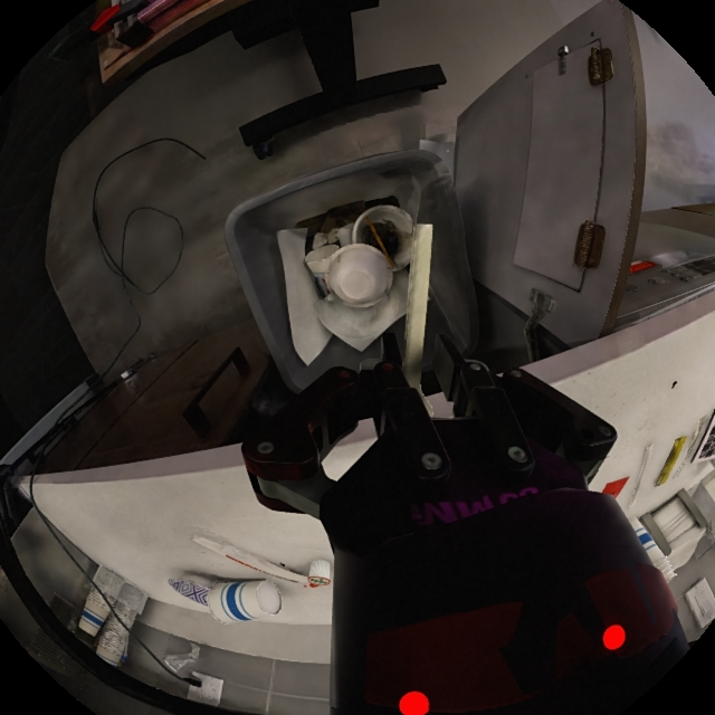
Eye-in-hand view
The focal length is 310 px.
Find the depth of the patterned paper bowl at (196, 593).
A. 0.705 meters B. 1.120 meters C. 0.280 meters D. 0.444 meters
D.

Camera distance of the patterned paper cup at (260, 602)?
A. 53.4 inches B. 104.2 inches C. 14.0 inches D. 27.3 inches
C.

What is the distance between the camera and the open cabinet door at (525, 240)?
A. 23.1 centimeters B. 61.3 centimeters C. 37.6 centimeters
C.

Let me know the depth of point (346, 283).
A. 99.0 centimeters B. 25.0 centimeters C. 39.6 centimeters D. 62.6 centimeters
D.

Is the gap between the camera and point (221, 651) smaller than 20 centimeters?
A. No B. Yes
A.

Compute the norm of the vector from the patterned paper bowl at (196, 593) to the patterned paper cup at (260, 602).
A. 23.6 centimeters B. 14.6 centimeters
A.

